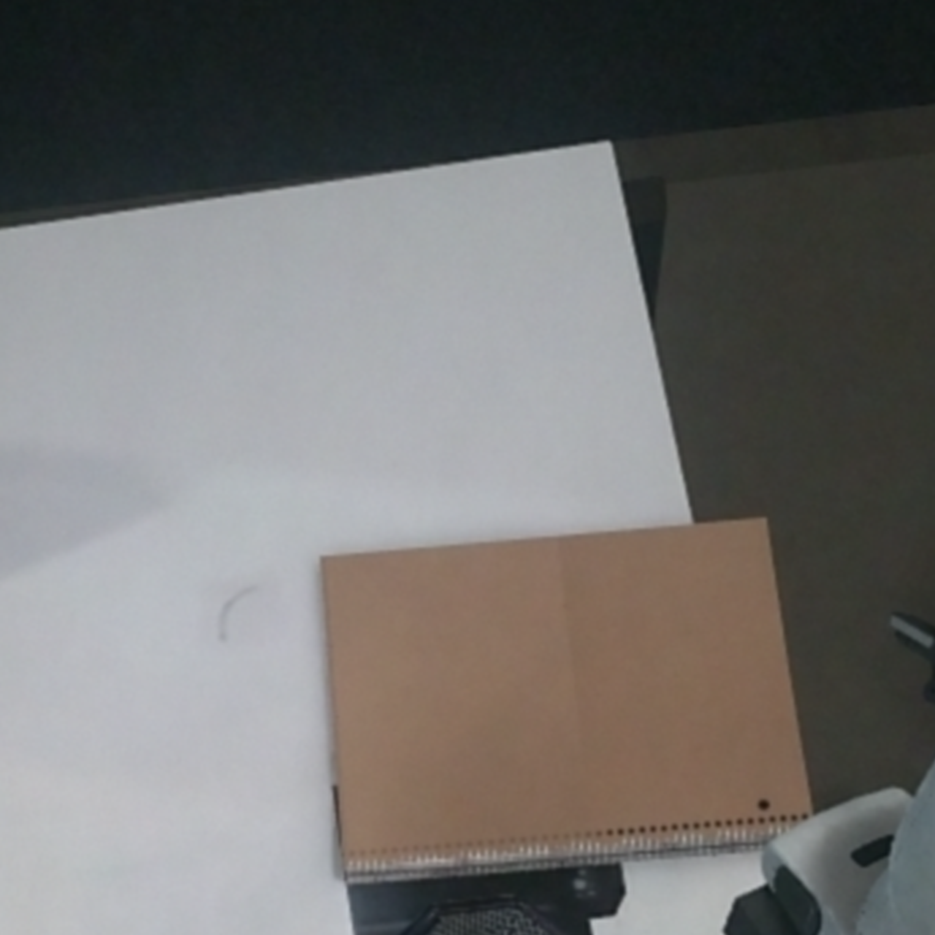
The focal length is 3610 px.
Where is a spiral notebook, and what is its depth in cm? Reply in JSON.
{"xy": [456, 687], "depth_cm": 200.5}
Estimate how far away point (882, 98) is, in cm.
308.9
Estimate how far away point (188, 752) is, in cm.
201.3
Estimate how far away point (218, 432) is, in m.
2.117
